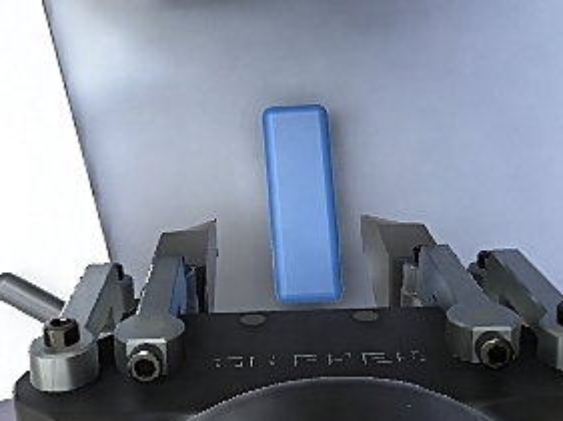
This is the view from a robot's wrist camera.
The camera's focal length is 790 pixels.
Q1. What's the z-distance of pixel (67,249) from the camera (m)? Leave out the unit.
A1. 0.271

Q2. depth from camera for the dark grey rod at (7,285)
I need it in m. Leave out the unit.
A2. 0.262

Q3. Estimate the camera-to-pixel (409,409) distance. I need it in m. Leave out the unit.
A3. 0.088

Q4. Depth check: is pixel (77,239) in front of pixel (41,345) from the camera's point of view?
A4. nope

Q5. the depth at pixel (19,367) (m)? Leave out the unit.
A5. 0.271

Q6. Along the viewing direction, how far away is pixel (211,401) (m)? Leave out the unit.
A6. 0.113

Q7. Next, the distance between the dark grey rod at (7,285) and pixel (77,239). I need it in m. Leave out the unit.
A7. 0.027

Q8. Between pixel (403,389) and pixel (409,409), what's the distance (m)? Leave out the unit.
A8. 0.005

